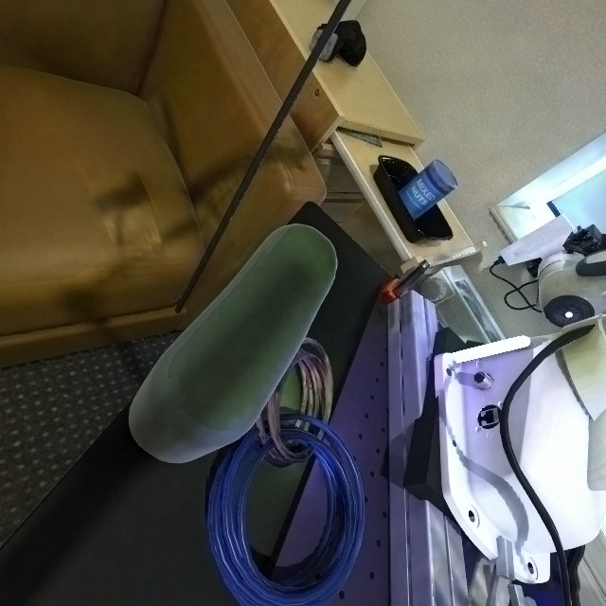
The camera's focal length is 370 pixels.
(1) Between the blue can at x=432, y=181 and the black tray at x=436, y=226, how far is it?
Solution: 13.7 centimetres
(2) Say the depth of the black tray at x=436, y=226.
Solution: 83.2 centimetres
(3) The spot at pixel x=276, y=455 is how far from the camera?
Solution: 28.4 centimetres
